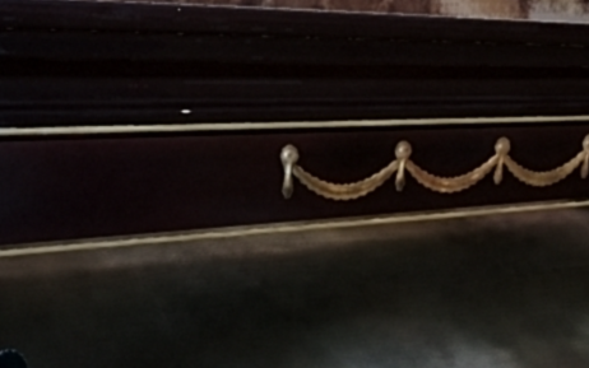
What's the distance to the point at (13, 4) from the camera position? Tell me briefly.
Estimated at 609 mm.
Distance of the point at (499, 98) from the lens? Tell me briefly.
820 mm.
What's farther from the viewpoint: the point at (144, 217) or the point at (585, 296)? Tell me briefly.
The point at (585, 296).
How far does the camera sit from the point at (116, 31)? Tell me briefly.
641 mm.
